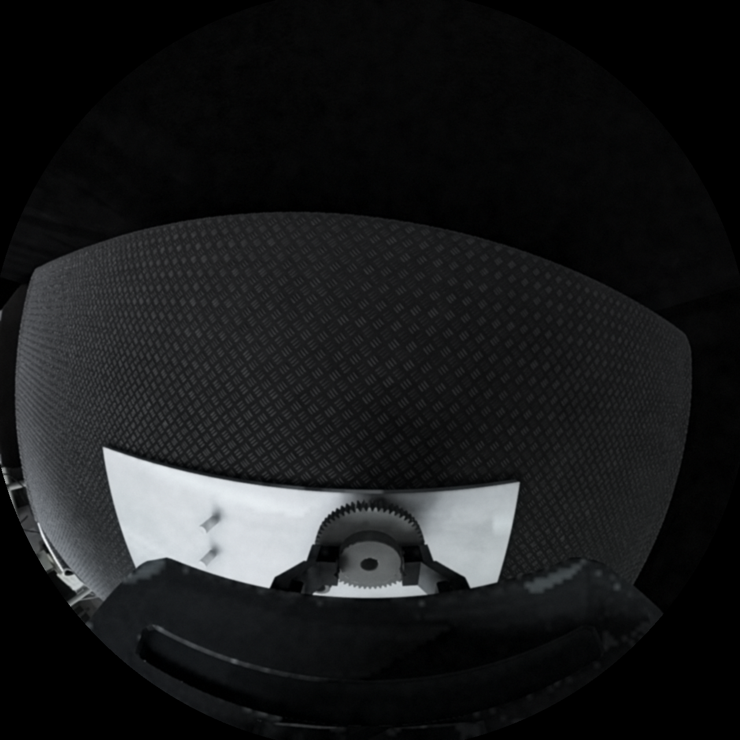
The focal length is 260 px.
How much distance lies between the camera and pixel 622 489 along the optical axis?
16.0cm

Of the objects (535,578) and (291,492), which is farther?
(291,492)

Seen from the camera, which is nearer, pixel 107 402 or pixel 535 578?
pixel 535 578

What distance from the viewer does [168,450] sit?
0.552 ft

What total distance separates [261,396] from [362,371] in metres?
0.07

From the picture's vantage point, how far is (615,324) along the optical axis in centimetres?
16.6

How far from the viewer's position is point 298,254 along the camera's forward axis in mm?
169

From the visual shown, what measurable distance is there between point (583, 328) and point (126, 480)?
43.6cm

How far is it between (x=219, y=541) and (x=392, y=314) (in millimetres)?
223

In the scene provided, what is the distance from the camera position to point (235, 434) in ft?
0.55

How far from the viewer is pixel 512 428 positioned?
16.5 cm

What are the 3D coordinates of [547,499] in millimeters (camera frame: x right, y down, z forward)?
(145, 106, 162)

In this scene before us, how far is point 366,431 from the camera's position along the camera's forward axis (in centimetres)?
16.7

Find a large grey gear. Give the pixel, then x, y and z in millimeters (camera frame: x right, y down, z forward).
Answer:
(365, 531), at (-2, 86, 122)

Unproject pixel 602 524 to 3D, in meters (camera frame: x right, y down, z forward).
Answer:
(0.237, 0.157, 0.159)

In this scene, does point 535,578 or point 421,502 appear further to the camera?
point 421,502

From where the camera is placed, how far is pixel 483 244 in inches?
6.64

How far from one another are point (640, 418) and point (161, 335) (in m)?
0.46
